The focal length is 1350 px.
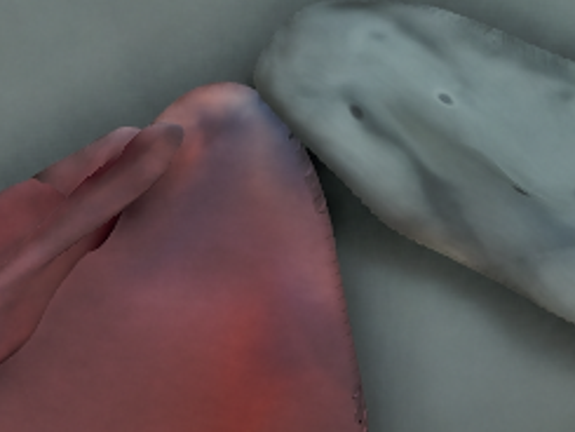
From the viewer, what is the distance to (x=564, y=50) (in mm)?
167

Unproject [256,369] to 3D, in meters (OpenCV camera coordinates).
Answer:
(-0.004, 0.019, 0.168)

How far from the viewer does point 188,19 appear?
0.553 feet

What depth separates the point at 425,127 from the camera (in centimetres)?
15.8

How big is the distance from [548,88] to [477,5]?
0.051 ft

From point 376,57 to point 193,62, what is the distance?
1.01 inches

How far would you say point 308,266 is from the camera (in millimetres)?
165

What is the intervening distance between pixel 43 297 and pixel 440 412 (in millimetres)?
54

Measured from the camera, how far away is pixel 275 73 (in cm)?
16.0

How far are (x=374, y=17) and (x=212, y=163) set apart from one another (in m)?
0.03

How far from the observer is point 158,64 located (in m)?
0.17

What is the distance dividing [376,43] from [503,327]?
0.04 m

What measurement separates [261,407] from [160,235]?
0.082 ft

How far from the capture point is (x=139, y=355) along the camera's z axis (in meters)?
0.17

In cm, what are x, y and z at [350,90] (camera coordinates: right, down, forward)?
(0.7, -1.5, 15.8)

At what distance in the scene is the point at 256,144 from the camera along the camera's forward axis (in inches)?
6.38

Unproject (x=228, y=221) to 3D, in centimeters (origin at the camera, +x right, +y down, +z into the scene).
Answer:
(-0.7, 0.1, 16.4)

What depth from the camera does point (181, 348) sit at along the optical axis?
168 mm
